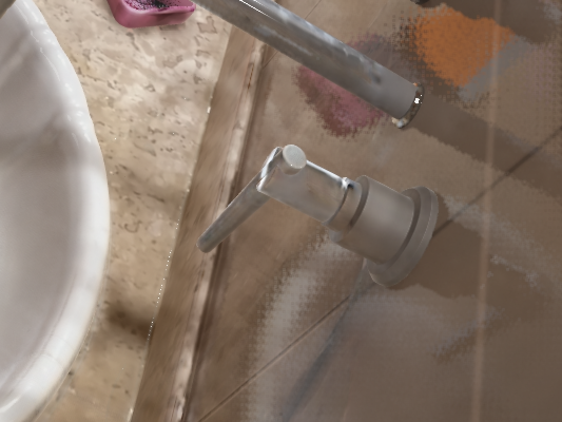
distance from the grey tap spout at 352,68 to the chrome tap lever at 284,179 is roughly 4 inches
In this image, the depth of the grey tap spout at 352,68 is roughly 25 inches.
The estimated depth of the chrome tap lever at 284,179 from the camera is 22 inches.
